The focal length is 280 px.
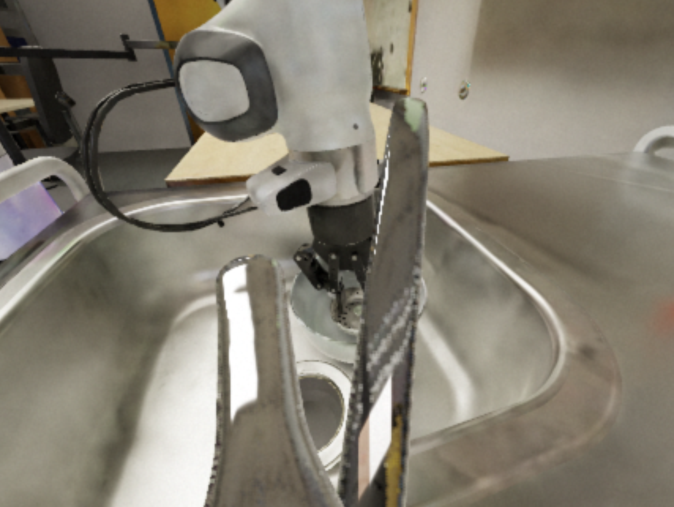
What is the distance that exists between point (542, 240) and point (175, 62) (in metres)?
0.395

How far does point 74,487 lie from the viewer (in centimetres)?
25.4

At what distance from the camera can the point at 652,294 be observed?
225 millimetres

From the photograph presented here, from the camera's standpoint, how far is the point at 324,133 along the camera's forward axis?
23.0 centimetres

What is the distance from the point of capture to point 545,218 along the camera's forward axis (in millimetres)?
341

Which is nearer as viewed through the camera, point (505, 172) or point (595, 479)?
point (595, 479)

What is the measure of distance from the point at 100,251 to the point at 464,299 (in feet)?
1.384

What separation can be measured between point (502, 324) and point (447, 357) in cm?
9.8

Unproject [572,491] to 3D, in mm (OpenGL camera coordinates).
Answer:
(110, -111, -126)

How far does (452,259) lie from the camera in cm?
33.8

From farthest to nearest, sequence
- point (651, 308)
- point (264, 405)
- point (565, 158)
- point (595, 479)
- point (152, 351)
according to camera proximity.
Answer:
point (565, 158)
point (152, 351)
point (651, 308)
point (595, 479)
point (264, 405)

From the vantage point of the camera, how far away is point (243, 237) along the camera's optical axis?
0.438 m

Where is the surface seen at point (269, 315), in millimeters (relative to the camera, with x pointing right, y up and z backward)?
(-16, -15, -73)

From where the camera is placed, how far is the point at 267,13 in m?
0.197

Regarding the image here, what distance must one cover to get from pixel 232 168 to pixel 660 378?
56.6 centimetres

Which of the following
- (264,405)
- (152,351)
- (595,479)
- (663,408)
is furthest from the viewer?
(152,351)

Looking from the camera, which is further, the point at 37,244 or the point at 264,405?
the point at 37,244

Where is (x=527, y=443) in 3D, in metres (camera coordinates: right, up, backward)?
(0.099, -0.097, -0.141)

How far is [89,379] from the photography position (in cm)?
29.7

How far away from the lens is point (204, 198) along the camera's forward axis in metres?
0.403

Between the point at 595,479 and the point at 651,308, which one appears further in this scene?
the point at 651,308

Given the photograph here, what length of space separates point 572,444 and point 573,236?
258 millimetres
